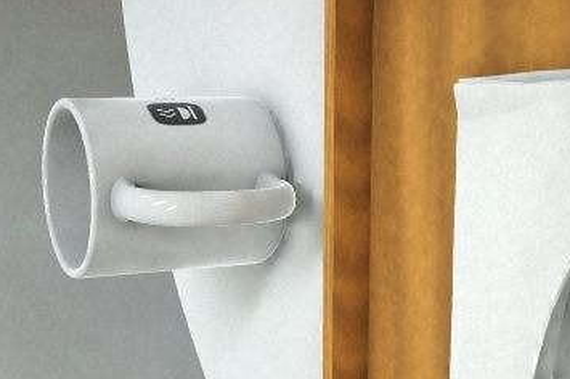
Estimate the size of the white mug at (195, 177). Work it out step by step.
Real size ≈ 12.3 cm
Edge pixels: (43, 190), (288, 170)
Apparent size = √((288 − 43)² + (190 − 170)²) = 246 px
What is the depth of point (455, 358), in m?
0.383
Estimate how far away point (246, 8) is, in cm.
53.5
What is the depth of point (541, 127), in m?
0.329
